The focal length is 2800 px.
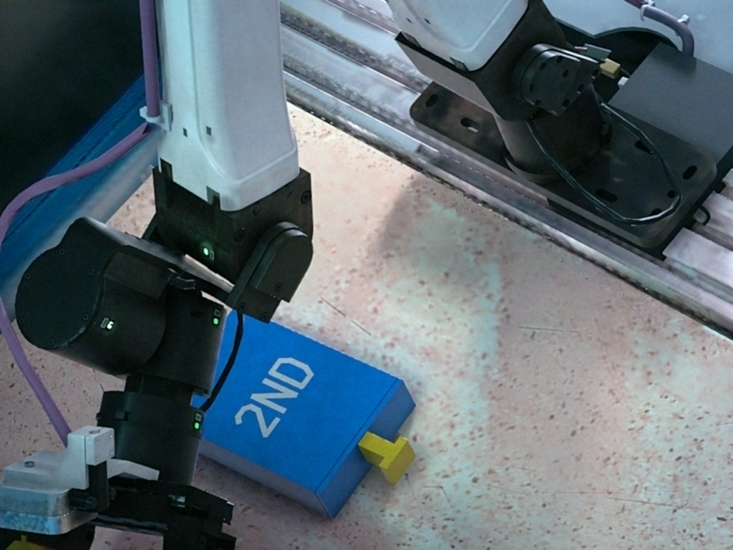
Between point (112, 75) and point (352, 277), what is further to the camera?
point (112, 75)

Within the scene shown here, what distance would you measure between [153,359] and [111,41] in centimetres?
41.9

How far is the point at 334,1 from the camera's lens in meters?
1.886

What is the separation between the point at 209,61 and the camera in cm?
143.2

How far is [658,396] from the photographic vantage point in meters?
1.610

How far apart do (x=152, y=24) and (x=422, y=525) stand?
349 millimetres

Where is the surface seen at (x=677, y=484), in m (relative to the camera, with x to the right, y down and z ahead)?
(0.174, 0.117, 1.572)

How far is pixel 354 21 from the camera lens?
1.857 m

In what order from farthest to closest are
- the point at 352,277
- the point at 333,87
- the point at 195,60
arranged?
the point at 333,87 > the point at 352,277 > the point at 195,60

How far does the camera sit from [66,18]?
1.827 m

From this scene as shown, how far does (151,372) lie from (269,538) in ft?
0.577

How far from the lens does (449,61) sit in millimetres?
1587

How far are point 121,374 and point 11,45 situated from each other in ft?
1.246

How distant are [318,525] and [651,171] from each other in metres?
0.291

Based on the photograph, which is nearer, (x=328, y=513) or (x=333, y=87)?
(x=328, y=513)

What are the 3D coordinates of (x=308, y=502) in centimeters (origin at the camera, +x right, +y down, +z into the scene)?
(-3.4, 13.2, 163.0)

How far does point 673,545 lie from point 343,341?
0.860 feet

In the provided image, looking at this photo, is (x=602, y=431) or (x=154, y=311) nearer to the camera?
(x=154, y=311)

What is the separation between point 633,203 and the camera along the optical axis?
65.61 inches

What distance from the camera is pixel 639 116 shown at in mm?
1715

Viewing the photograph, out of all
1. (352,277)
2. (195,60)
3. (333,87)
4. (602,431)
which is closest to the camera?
(195,60)

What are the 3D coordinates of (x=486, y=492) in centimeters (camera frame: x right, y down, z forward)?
(6.9, 12.5, 160.7)

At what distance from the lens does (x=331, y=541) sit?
1.620 meters
